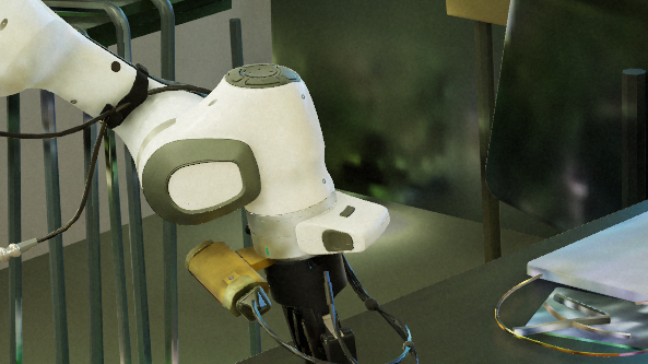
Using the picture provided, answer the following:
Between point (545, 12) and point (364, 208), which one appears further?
point (545, 12)

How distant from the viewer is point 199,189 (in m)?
3.54

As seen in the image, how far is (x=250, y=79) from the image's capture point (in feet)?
11.62

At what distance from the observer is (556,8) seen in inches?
194.44

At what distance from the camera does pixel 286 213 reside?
140.43 inches

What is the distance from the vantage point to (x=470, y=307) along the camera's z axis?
13.542ft

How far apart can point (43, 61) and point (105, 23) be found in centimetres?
135.8

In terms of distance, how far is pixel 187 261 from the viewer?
3.65 m

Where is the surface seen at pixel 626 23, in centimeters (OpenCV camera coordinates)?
(39.0, -20.4, 487.0)

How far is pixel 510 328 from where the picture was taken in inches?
159.87

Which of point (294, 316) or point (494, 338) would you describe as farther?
point (494, 338)

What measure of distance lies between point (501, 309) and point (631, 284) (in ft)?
0.48

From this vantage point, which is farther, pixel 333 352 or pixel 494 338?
pixel 494 338

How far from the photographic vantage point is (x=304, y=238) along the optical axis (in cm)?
357.2

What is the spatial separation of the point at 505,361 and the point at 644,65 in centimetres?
99.2

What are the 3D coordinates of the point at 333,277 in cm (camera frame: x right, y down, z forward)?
(0.9, 9.1, 361.1)

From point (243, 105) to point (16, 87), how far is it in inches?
8.36
